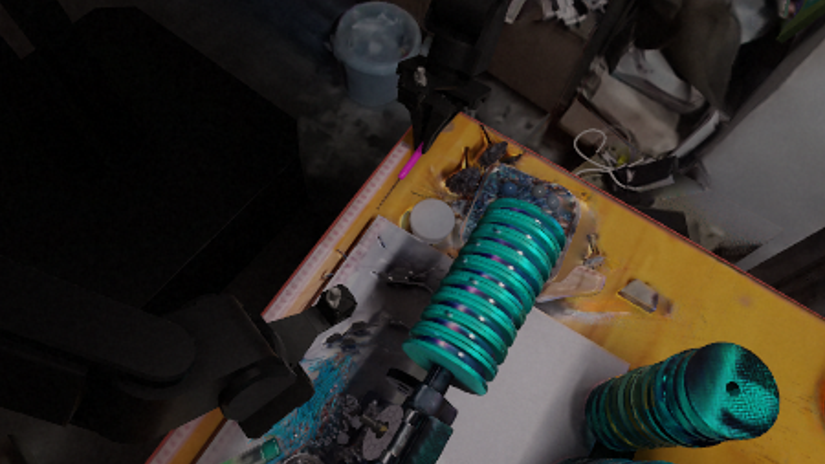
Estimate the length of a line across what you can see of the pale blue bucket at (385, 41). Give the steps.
True size ≈ 25.3 cm
Edges: (348, 93), (393, 3)
Apparent size = √((393 - 348)² + (93 - 3)²) = 101 px
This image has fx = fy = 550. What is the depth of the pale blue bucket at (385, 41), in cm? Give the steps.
Distance from the camera = focal length · true size / apparent size = 550 · 25.3 / 101 = 137.8 cm
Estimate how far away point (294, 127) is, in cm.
117.6
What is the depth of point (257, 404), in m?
0.426
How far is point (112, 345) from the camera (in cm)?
31.3
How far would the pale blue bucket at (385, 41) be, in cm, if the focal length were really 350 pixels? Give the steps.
Distance from the camera = focal length · true size / apparent size = 350 · 25.3 / 101 = 87.7 cm
